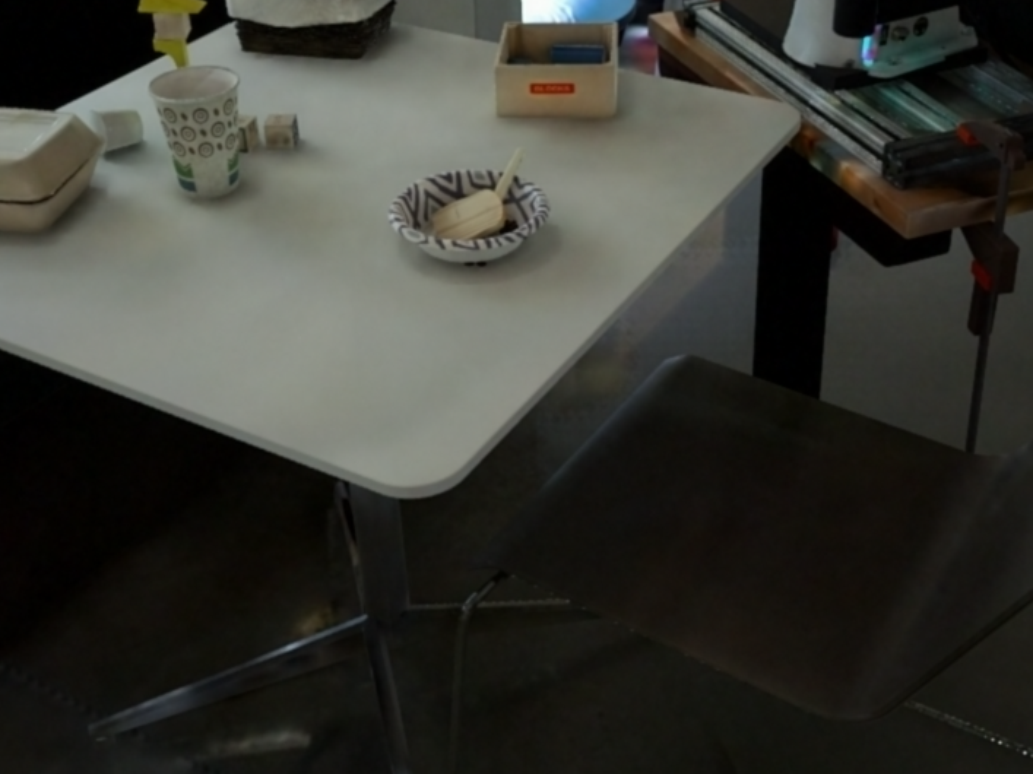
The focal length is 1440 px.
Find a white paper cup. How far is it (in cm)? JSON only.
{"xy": [205, 170], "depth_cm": 143.8}
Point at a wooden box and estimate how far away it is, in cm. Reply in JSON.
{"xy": [564, 82], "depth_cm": 158.5}
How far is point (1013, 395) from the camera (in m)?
2.349
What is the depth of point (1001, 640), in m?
1.896
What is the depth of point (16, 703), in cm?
184.4
